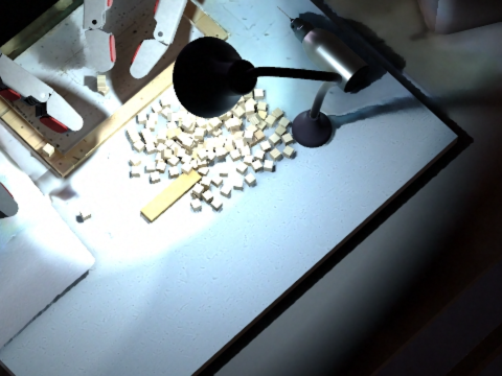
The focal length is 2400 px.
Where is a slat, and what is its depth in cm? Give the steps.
Pixel: (172, 194)
Endpoints: (145, 217), (196, 173)
Apparent span = √((196 − 145)² + (217 − 173)²) = 67 px
Real span ≈ 8.1 cm
Distance from the camera = focal length × real span / apparent span = 2400 × 8.1 / 67 = 290.1 cm
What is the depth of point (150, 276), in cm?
274.3
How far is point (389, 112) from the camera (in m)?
2.83
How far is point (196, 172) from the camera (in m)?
2.79
